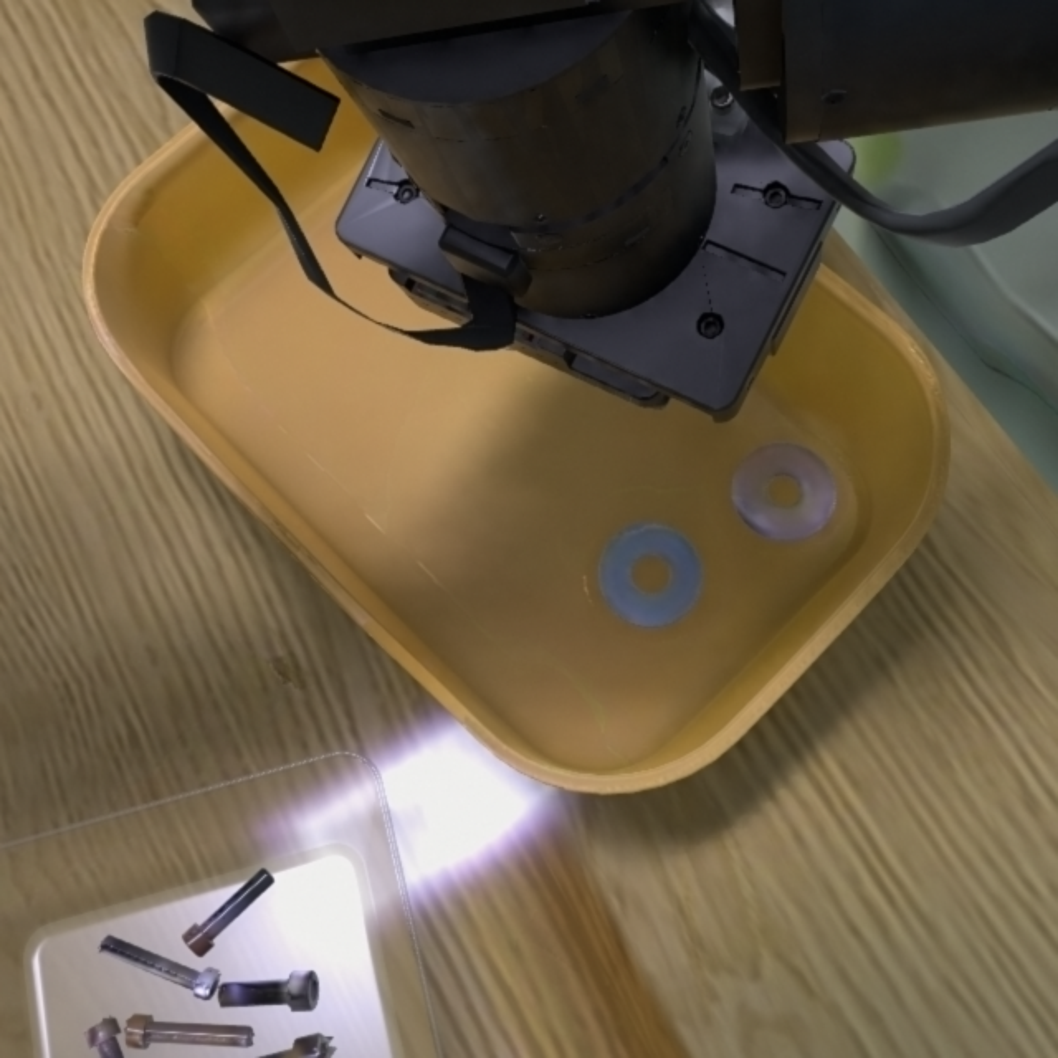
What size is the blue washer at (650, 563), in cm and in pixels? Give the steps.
Actual size: about 3.4 cm
Edges: (650, 522), (650, 627)
Size in pixels = 627 - 522 = 105 px
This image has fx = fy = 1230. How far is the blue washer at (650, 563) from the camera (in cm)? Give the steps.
Distance from the camera = focal length * actual size / size in pixels = 1230 * 3.4 / 105 = 39.8 cm
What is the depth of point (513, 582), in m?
0.38
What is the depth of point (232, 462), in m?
0.35
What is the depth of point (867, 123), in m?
0.18
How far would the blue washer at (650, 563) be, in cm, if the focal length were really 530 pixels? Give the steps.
Distance from the camera = focal length * actual size / size in pixels = 530 * 3.4 / 105 = 17.2 cm
